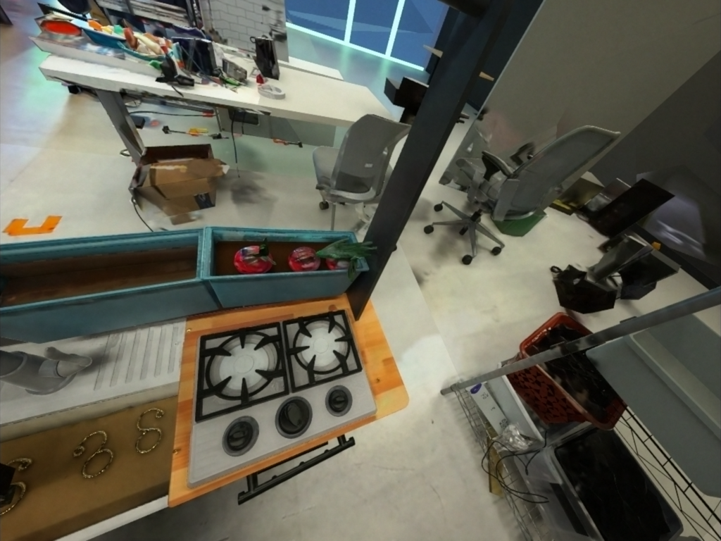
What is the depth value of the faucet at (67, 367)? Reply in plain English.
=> Around 0.313 m.
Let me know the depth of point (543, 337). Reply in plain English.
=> Maybe 0.849 m.
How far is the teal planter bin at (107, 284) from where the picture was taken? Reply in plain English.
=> Depth: 0.322 m.
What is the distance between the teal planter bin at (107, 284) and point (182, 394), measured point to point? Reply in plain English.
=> Estimated: 0.205 m.
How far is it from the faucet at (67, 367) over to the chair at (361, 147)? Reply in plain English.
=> Roughly 0.920 m in a straight line.
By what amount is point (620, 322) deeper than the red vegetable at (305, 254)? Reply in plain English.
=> 0.404 m.
